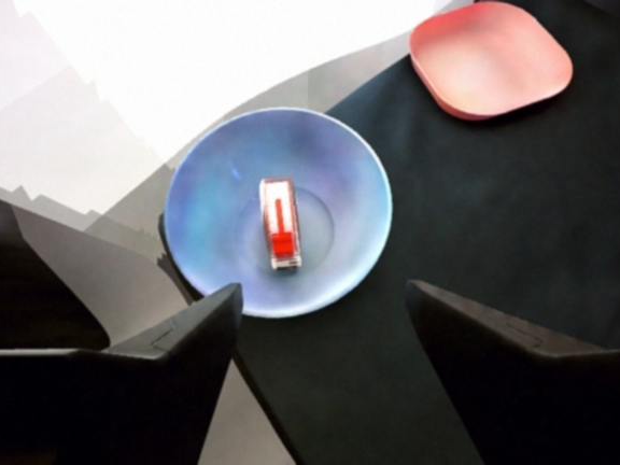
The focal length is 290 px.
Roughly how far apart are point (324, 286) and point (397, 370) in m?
0.085

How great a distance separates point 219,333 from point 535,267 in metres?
0.265

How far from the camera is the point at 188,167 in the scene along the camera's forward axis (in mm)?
201

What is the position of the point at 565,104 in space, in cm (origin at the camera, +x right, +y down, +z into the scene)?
(24.8, -12.5, 29.8)

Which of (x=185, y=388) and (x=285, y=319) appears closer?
(x=185, y=388)

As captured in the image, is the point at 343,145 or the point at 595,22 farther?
the point at 595,22

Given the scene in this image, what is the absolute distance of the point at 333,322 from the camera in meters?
0.231

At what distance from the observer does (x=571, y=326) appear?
0.758ft

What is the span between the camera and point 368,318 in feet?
0.762

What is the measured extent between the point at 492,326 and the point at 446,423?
0.187 m

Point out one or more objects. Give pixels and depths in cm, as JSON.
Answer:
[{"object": "tape measure", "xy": [279, 194], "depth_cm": 18.9}, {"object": "pink dish", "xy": [526, 66], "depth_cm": 31.1}]

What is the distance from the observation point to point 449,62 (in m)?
0.314

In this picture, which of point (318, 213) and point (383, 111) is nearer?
point (318, 213)

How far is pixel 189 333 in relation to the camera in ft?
0.216

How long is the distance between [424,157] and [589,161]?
144 millimetres

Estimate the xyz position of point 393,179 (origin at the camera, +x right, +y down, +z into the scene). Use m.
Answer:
(0.076, -0.050, 0.273)

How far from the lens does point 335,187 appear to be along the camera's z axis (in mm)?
244

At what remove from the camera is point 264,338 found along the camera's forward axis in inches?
8.93
